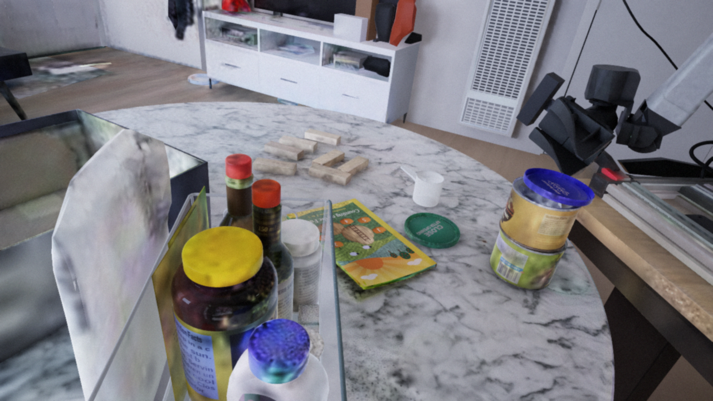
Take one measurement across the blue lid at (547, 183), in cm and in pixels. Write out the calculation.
True span ≈ 9.1 cm
Opposite edges: (523, 175), (593, 198)
Span in the image = √((593 - 523)² + (198 - 175)²) = 74 px
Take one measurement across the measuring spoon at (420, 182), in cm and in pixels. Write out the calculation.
True span ≈ 5.9 cm
Opposite edges: (416, 203), (423, 170)
Span in the image = √((423 - 416)² + (203 - 170)²) = 34 px
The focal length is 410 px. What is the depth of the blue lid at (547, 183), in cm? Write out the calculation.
Distance from the camera = focal length × true span / span in the image = 410 × 9.1 / 74 = 50.4 cm
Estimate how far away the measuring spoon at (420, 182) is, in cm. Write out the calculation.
Distance from the camera = focal length × true span / span in the image = 410 × 5.9 / 34 = 71.1 cm
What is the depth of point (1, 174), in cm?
55.9
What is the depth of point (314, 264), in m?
0.434
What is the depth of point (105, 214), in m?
0.260
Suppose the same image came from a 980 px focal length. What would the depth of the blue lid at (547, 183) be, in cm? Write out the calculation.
Distance from the camera = focal length × true span / span in the image = 980 × 9.1 / 74 = 120.5 cm
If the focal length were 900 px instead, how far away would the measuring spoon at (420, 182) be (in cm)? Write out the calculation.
Distance from the camera = focal length × true span / span in the image = 900 × 5.9 / 34 = 156.2 cm
